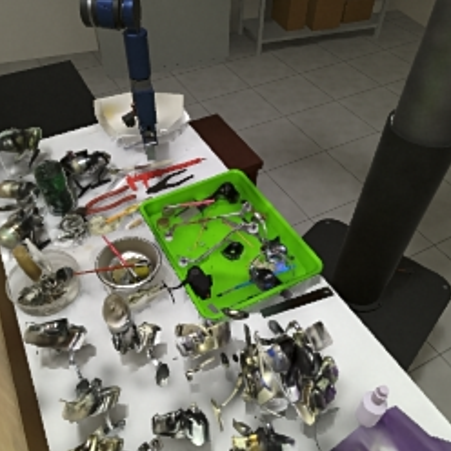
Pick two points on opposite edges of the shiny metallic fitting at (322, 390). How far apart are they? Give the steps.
True span: about 10.5 cm
Edge pixels: (312, 423), (332, 360)
Span in pixels = sqrt((332 - 312)^2 + (423 - 360)^2) = 66 px
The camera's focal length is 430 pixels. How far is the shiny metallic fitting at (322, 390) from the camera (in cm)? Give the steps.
Distance from the camera = focal length * true span / span in pixels = 430 * 10.5 / 66 = 68.4 cm
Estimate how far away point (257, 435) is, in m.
0.632
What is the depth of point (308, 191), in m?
2.214
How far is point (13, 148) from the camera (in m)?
1.079
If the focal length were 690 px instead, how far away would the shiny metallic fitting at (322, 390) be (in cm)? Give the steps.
Distance from the camera = focal length * true span / span in pixels = 690 * 10.5 / 66 = 109.8 cm
